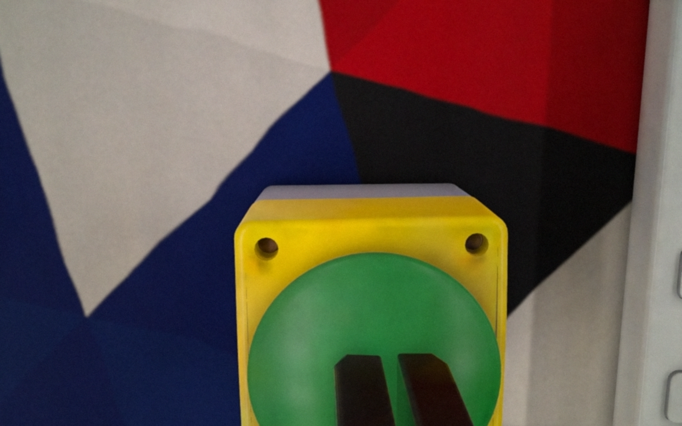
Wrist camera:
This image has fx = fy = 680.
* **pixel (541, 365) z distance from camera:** 25.2 cm.
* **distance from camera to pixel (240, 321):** 17.8 cm.
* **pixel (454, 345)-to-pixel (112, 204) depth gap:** 8.4 cm.
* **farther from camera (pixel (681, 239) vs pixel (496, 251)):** Pixel (681, 239).
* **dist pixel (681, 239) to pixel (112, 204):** 19.0 cm.
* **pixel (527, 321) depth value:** 24.9 cm.
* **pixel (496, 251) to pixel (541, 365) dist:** 9.7 cm.
